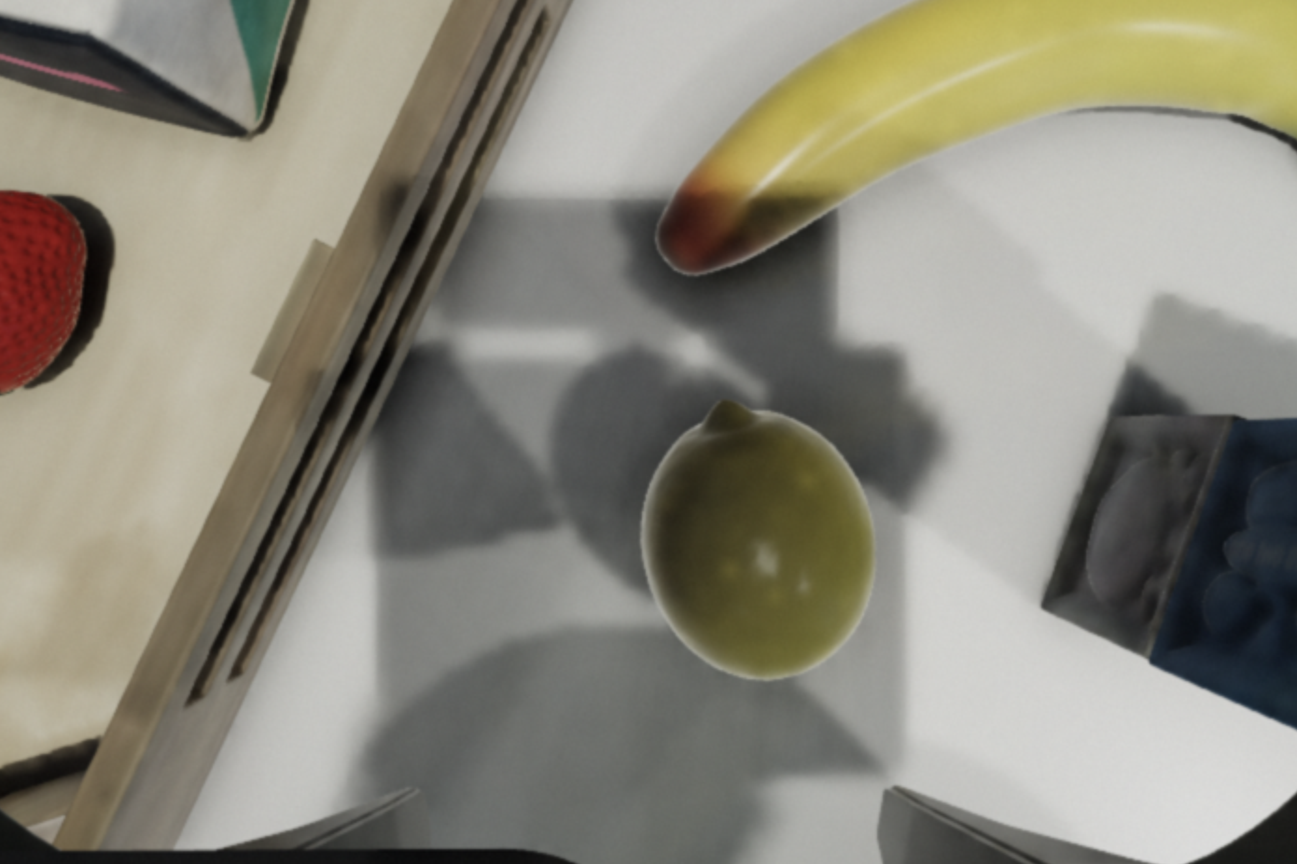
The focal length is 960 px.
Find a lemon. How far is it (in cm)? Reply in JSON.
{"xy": [799, 549], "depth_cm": 19.7}
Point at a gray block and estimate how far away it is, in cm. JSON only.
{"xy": [1118, 501], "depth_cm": 23.0}
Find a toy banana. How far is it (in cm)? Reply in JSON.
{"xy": [1010, 47], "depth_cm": 21.5}
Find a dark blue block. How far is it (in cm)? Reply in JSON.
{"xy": [1286, 545], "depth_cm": 17.0}
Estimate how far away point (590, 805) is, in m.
0.246
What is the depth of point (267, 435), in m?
0.193
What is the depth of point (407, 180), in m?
0.194
